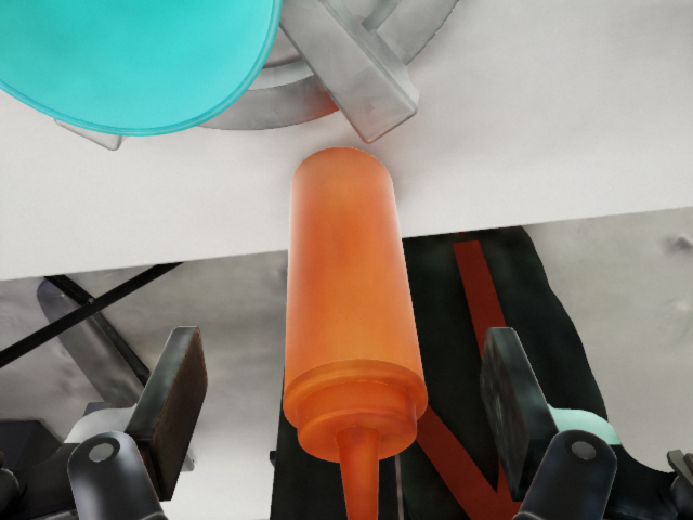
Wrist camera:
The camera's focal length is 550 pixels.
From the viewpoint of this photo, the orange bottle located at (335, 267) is 14.3 cm away.
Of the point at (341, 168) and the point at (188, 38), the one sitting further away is the point at (341, 168).
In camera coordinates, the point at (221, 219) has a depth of 20.2 cm.
